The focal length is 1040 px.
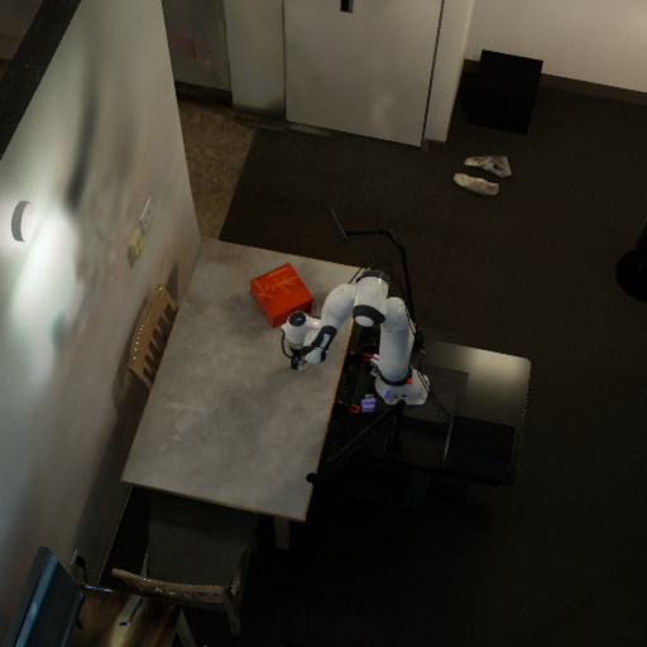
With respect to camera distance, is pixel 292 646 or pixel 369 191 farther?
pixel 369 191

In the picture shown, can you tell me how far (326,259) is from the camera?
18.378ft

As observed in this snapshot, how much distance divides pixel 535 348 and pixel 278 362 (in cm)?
157.2

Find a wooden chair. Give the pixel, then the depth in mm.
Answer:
(158, 307), 4458 mm

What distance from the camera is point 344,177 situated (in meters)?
5.880

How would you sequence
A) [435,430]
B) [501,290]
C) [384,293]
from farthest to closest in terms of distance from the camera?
[501,290]
[435,430]
[384,293]

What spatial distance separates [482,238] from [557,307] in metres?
0.571

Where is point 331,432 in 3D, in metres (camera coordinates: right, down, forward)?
(0.040, 0.535, 5.096)

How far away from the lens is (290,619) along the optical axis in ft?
15.225

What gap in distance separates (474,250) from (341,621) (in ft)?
6.968

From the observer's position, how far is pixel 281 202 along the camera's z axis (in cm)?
578.6

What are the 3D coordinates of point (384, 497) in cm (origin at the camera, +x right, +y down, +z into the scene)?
(28.5, 80.8, 483.8)

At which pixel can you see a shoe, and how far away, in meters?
(479, 186), 5.790 meters

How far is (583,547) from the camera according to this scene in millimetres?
4825

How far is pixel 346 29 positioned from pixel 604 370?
7.165 ft

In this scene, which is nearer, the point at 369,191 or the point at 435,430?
the point at 435,430

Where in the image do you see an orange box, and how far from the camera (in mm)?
(288, 292), 4489 mm

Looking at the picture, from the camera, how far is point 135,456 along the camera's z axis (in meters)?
4.210

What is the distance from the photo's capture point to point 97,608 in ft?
12.944

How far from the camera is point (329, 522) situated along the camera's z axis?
4.868 metres
